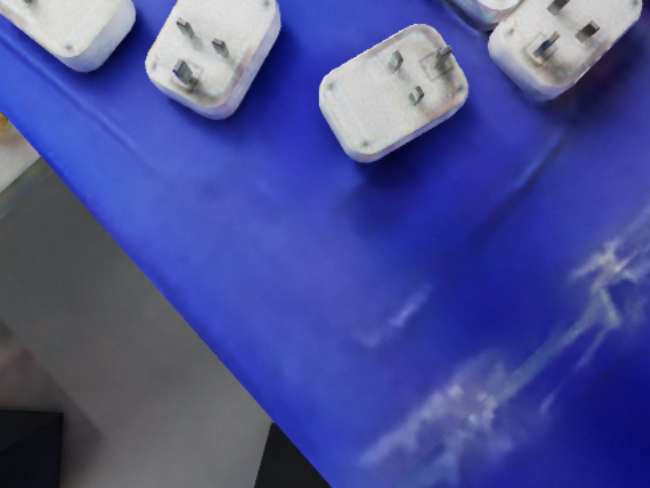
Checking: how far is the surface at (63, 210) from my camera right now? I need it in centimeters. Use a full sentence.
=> The surface at (63, 210) is at a depth of 112.5 centimeters.
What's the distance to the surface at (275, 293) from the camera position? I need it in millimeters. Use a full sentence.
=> From the viewpoint of this photo, the surface at (275, 293) is 375 millimeters away.
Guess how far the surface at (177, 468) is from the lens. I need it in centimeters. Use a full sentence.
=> Looking through the camera, the surface at (177, 468) is about 111.9 centimeters away.
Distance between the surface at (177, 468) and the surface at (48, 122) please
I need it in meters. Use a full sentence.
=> The direct distance between the surface at (177, 468) and the surface at (48, 122) works out to 0.894 meters.
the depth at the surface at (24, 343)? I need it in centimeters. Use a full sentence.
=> The surface at (24, 343) sits 111.9 centimeters from the camera.
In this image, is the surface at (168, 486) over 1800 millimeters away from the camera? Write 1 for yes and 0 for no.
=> 0
